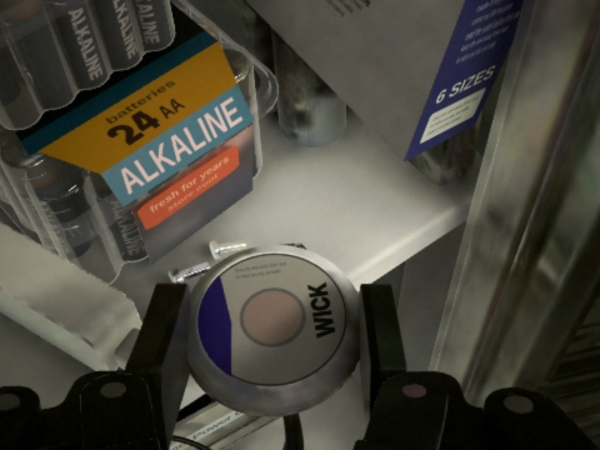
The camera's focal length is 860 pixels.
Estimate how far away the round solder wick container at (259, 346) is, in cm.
21.0
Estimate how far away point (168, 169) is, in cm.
22.6
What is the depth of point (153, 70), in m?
0.236
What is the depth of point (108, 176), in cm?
21.8
